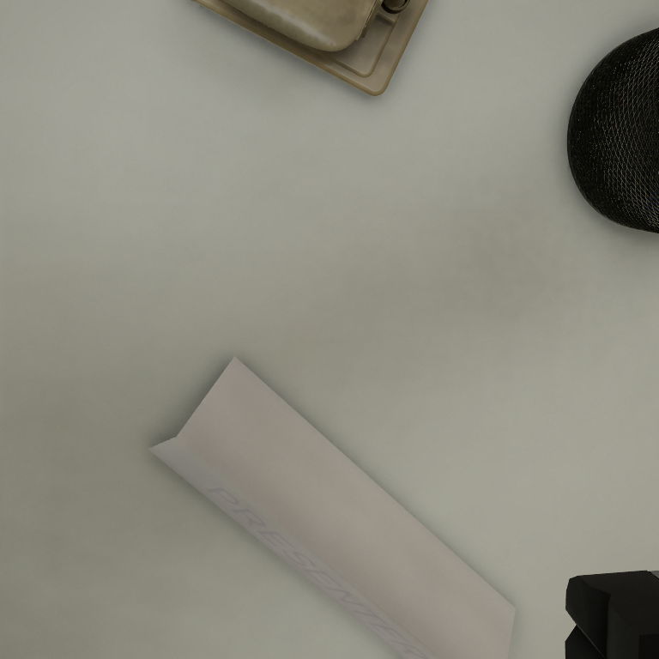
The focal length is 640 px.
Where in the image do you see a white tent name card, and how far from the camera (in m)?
(320, 500), 0.288 m

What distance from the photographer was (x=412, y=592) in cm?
29.9

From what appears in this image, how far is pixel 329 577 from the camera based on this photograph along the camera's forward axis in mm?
295

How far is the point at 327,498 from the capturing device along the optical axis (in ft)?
0.955

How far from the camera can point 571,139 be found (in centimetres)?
27.6

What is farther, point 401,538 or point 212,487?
point 401,538

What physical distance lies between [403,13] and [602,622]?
0.241 meters

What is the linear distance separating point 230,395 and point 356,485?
7.6cm

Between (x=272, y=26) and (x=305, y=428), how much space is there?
170mm

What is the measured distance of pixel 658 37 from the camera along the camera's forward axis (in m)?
0.237

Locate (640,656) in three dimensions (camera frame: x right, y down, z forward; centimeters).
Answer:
(3.4, 3.5, 6.9)

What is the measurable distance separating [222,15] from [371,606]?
0.260m

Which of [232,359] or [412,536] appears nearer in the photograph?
[232,359]

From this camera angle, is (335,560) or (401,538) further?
(401,538)

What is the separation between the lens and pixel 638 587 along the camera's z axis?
0.079 meters

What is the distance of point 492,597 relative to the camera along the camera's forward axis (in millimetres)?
331

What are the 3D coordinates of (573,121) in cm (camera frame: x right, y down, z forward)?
(10.4, -8.8, 27.3)

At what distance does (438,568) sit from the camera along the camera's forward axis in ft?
1.037
